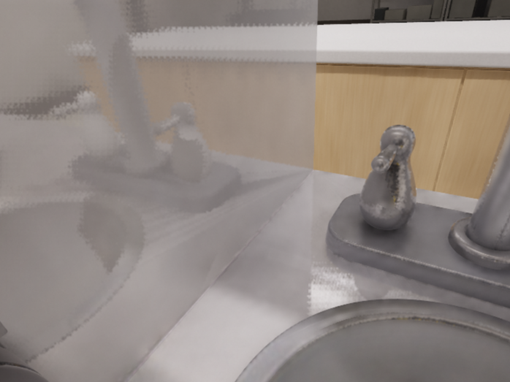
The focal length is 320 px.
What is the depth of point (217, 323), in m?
0.14
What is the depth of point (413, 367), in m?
0.15
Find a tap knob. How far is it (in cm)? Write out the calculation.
Location: (378, 201)
Edge pixels: (387, 128), (387, 230)
Span in the image = 230 - 128 = 102 px
True span ~ 5.1 cm
Distance from the camera = focal length * true span / span in the image = 320 * 5.1 / 102 = 16.0 cm
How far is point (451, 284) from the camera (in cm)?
14.9
